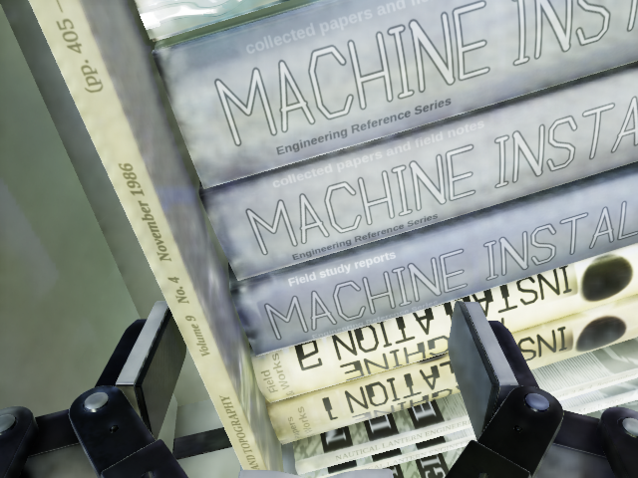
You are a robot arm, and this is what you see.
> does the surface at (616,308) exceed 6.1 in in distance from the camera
Yes
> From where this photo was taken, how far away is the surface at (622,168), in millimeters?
Roughly 181 mm
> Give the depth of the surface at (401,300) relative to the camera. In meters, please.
Roughly 0.189 m
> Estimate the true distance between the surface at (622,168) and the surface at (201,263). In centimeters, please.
Roughly 15.5 cm
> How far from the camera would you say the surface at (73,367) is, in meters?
Roughly 0.260 m
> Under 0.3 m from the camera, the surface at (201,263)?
Yes
